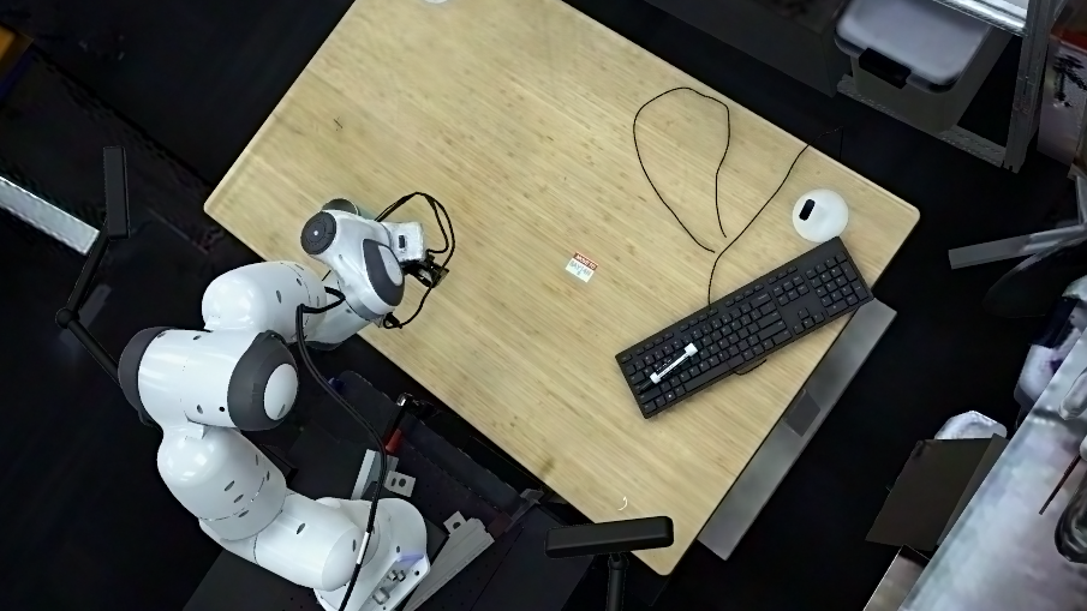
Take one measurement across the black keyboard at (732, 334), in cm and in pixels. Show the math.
Real size: about 44.2 cm
Edges: (630, 389), (858, 269)
Apparent size = sqrt((858 - 630)^2 + (389 - 269)^2) = 258 px
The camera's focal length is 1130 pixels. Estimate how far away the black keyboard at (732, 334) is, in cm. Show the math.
Depth = focal length * real size / apparent size = 1130 * 44.2 / 258 = 193.6 cm
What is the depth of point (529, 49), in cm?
222.0
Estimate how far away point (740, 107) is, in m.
2.068
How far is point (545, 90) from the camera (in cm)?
218.7
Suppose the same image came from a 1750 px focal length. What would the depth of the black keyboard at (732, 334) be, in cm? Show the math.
Depth = focal length * real size / apparent size = 1750 * 44.2 / 258 = 299.8 cm
